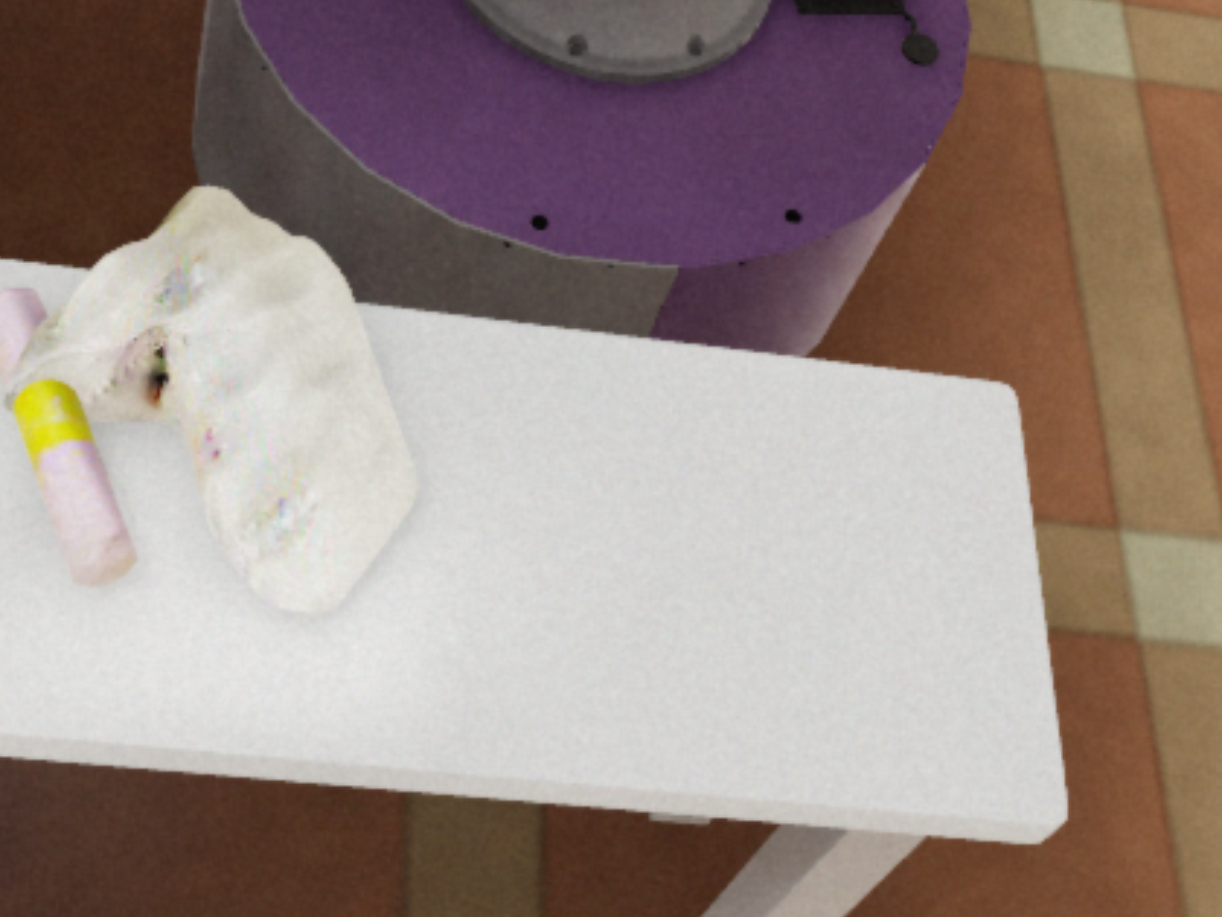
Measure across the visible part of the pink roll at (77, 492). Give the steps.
True size ≈ 10.3 cm
Edge pixels: (37, 381), (110, 582)
Size in the image = √((110 - 37)² + (582 - 381)²) = 214 px
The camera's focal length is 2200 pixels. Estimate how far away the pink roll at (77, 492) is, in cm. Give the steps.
Depth = focal length × true size / size in the image = 2200 × 10.3 / 214 = 105.9 cm
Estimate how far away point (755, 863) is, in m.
1.288
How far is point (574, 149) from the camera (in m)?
1.487
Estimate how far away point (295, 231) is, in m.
1.552
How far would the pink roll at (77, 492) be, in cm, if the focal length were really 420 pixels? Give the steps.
Depth = focal length × true size / size in the image = 420 × 10.3 / 214 = 20.2 cm
